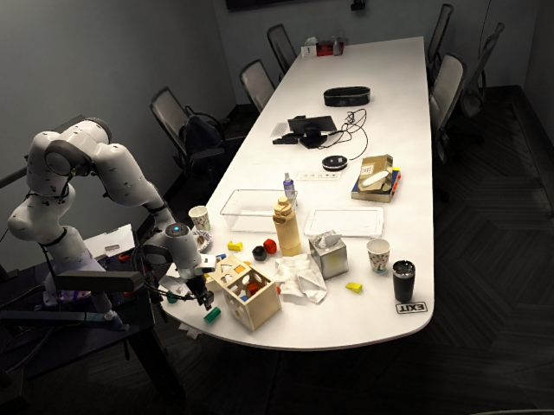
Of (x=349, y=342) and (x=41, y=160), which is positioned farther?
(x=349, y=342)

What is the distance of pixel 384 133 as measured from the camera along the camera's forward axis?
2.460m

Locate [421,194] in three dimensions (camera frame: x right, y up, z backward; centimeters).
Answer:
(66.8, 5.8, -190.8)

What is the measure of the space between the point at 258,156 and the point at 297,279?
3.833 ft

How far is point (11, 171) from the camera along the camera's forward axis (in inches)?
85.53

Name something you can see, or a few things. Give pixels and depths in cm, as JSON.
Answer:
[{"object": "silver tissue box", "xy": [335, 257], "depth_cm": 152.9}, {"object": "white rectangular panel", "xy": [352, 228], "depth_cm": 178.2}, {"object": "chair", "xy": [440, 156], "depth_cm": 265.3}, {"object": "backpack", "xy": [206, 133], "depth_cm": 304.7}, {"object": "black tablet console", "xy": [306, 124], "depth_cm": 244.0}]

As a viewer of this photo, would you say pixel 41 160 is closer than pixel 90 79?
Yes

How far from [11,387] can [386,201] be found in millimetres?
1564

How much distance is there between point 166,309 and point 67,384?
3.629 feet

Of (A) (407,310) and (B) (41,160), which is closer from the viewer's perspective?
(B) (41,160)

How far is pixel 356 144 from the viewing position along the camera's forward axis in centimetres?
240.8

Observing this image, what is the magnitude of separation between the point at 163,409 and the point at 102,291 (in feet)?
4.928

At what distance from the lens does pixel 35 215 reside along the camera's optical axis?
1255mm

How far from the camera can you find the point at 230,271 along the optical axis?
1516 mm

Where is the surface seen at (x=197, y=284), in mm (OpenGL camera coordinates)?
(-264, -255, -1370)

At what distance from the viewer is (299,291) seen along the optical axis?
1492 mm

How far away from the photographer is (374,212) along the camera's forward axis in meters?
1.849

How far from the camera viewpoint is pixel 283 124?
2.814 metres
